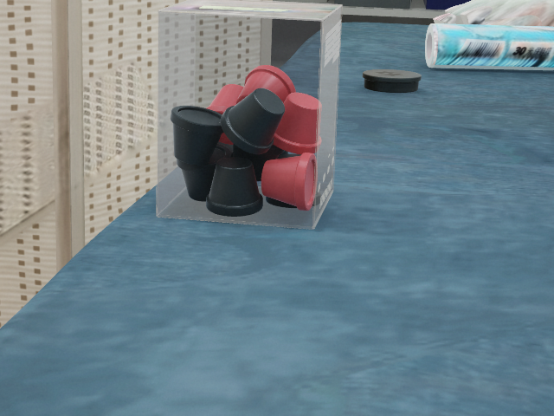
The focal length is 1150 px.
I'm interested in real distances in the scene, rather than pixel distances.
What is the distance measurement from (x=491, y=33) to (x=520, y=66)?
0.047 metres

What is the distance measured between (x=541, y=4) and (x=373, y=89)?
269 millimetres

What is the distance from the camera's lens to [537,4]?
3.901ft

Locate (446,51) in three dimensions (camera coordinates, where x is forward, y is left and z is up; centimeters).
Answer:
(115.4, -17.0, 15.7)

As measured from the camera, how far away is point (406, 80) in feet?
3.331

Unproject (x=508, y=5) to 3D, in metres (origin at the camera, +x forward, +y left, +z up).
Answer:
(1.207, -0.243, 0.212)

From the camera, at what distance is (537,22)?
3.916ft

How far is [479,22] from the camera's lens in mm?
1227

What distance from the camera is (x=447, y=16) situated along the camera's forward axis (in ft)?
4.136

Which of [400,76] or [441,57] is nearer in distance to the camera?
[400,76]

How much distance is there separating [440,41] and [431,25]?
0.023 meters

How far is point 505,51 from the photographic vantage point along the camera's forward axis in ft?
3.801

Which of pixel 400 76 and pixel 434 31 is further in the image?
pixel 434 31

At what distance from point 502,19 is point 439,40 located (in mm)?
99

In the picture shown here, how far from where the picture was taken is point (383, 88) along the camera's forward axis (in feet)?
3.342

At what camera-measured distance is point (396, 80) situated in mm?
1013
